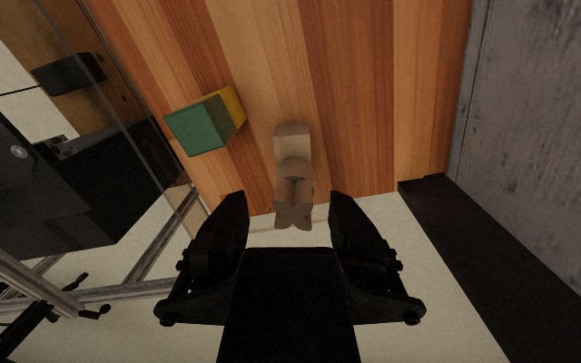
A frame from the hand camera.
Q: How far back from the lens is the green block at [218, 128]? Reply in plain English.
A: From where the picture was taken, the green block at [218, 128] is about 12.8cm away.
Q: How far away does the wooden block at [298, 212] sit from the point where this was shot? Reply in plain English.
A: The range from the camera to the wooden block at [298, 212] is 12.7cm.
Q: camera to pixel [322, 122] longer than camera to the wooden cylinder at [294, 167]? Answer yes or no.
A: yes
